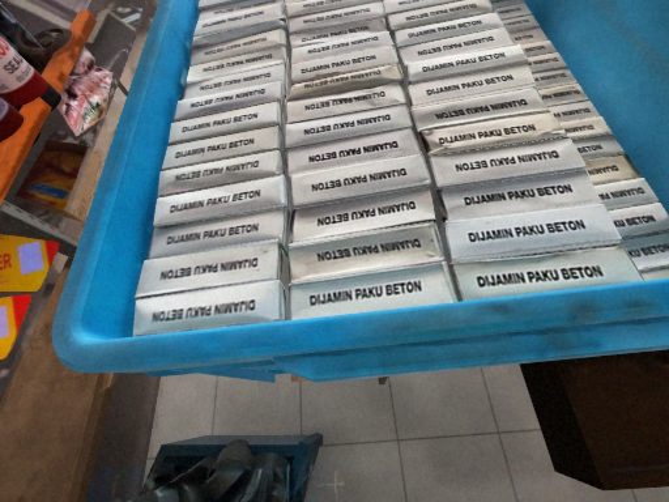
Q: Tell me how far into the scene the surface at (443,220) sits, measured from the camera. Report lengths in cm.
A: 18.8 cm.
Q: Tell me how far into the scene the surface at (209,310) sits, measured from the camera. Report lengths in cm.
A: 17.6 cm.
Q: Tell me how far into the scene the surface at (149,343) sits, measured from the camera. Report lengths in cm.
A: 14.0 cm.
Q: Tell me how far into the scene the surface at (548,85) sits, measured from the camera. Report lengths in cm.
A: 31.4 cm.
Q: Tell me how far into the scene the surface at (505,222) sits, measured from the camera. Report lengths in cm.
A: 18.1 cm.
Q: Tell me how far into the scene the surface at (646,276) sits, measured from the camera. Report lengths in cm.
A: 22.1 cm.
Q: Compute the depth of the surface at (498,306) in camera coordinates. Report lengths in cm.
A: 12.9 cm.
